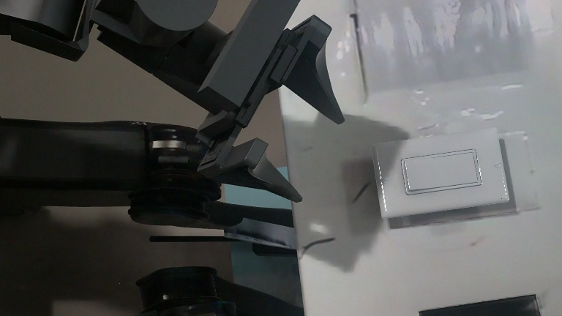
ok so the white switch rocker or the white switch located at (x=391, y=190), which is the big one
(1) the white switch (2) the white switch rocker
(1)

Looking at the picture, what's the actual width of the white switch located at (x=391, y=190)?
(1) 3.6 cm (2) 1.9 cm (3) 6.7 cm
(3)

Does the width of the white switch rocker exceed 6 cm?
(1) Yes (2) No
(2)

Depth estimate for the white switch rocker, please.
(1) 148.3 cm (2) 89.2 cm
(2)

What is the true 3D distance from the white switch located at (x=391, y=190) to the white switch rocker located at (x=455, y=164)?
(1) 5.9 cm (2) 9.5 cm
(1)

What is the distance between the camera and the white switch located at (x=391, y=190)?
(1) 89.3 cm (2) 144.3 cm
(1)

